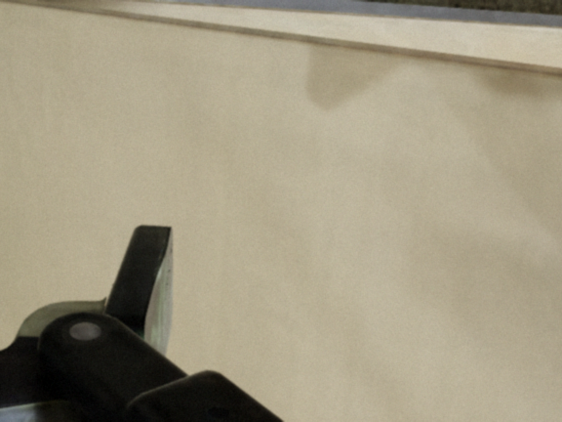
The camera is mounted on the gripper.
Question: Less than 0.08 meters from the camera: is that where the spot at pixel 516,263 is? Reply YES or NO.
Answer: NO

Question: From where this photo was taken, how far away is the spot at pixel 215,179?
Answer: approx. 0.225 meters

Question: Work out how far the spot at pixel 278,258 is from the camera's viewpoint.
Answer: approx. 0.216 meters

